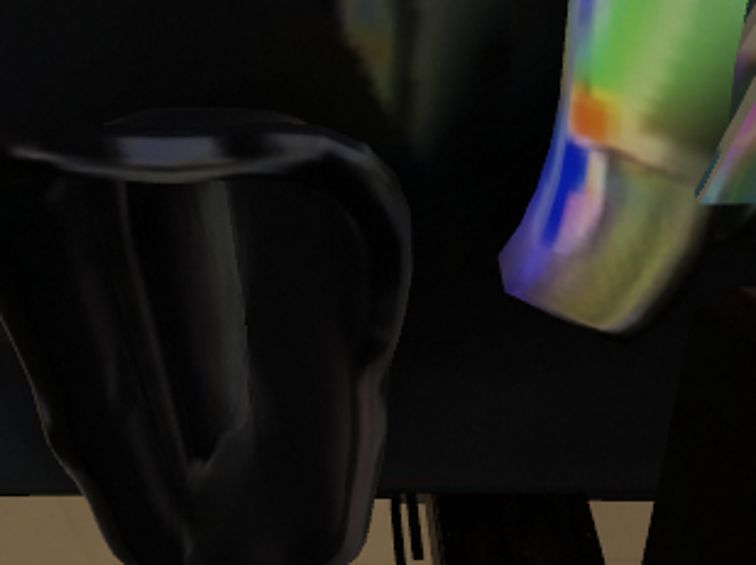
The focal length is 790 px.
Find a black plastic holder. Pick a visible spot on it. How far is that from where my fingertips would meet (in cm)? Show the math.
Where the fingertips would meet: pixel (239, 454), depth ≈ 6.4 cm
Black plastic holder: pixel (263, 258), depth ≈ 12.9 cm
Ahead = object depth − fingertip depth = 12.9 − 6.4 = 6.5 cm
Right of the fingertips ≈ 0.0 cm
Down from the fingertips ≈ -2.4 cm
Straight-line distance = √(ahead² + right² + down²) = √(6.5² + 0.0² + (-2.4)²) = 6.9 cm
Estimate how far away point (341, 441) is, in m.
0.141
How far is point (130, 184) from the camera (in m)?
0.113
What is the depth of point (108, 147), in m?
0.081
